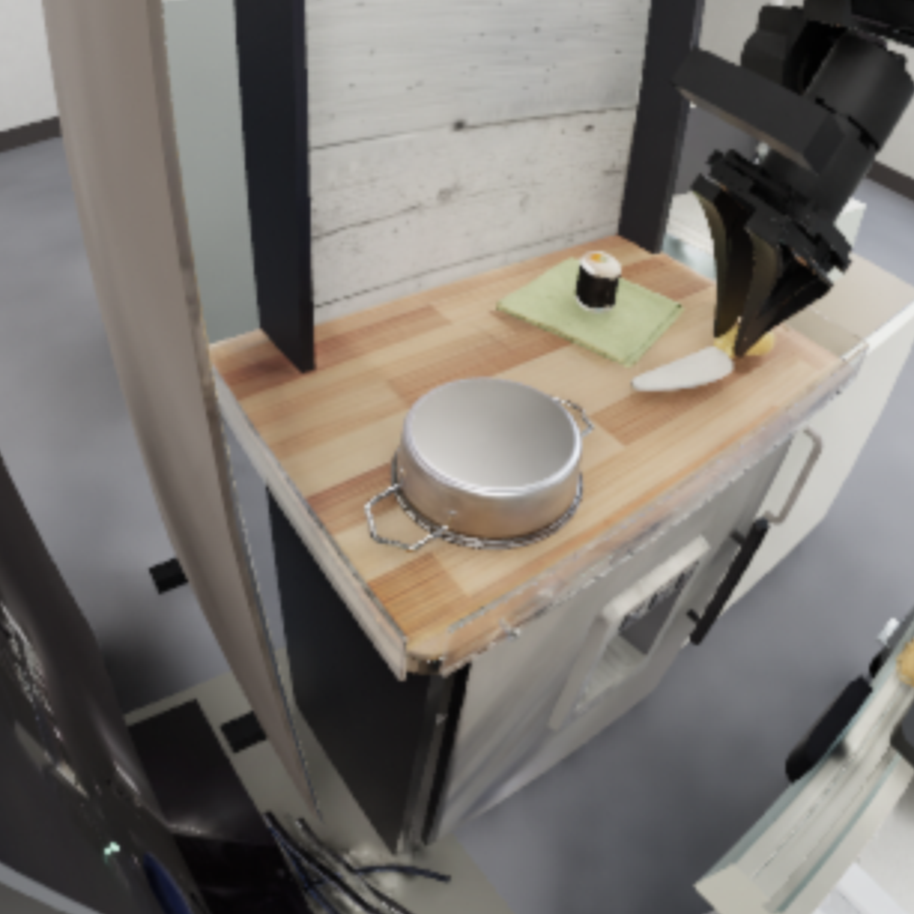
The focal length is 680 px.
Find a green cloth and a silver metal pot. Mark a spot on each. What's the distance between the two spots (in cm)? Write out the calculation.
Green cloth: at (637, 315), depth ≈ 45.9 cm
Silver metal pot: at (473, 464), depth ≈ 30.2 cm
Offset in the image plane ≈ 16.1 cm
Depth offset = 45.9 - 30.2 = 15.7 cm
Straight-line distance = sqrt(offset in the image plane^2 + depth offset^2) = sqrt(16.1^2 + 15.7^2) = 22.5 cm
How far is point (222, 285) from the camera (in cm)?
102.4
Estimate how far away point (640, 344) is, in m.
0.43
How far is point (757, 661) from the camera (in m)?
0.77
